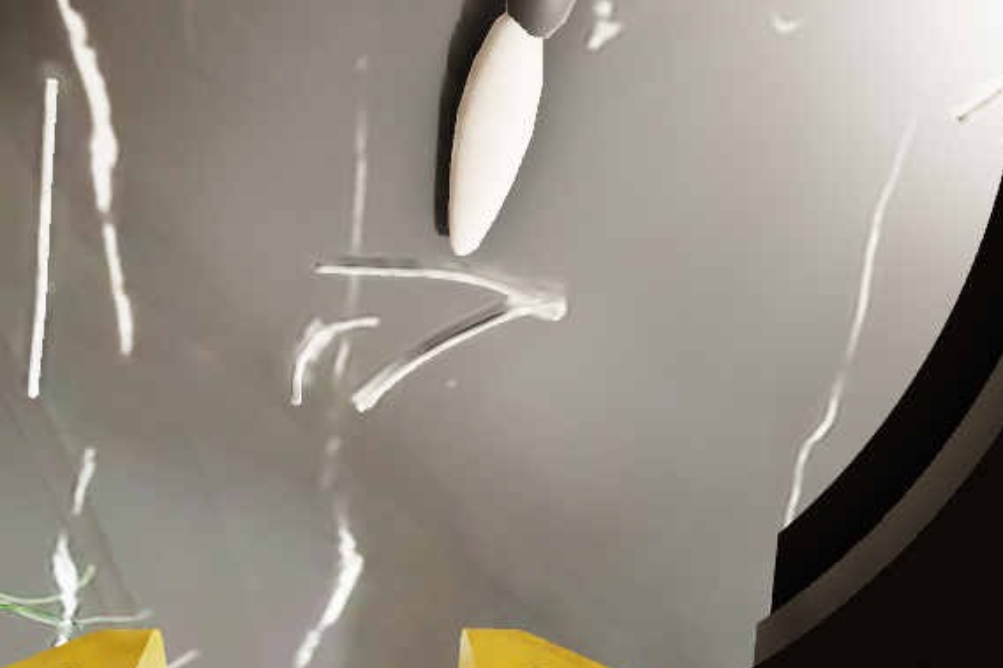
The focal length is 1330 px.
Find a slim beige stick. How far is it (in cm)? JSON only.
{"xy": [483, 173], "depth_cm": 18.8}
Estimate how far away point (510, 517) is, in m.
0.236
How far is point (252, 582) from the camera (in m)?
0.248
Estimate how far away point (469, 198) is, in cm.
19.2
